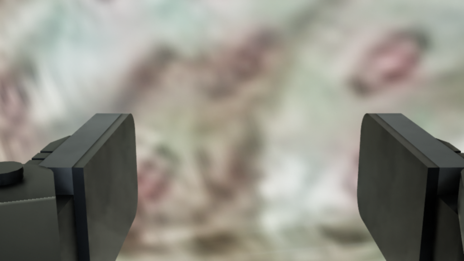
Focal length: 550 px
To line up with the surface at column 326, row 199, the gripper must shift right.
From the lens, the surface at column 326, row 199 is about 15.3 cm away.
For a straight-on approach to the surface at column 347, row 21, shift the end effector 2.6 cm to the right and 2.6 cm up.
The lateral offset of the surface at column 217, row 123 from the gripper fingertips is 0.7 cm to the left.
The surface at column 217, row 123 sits 14.6 cm from the camera.
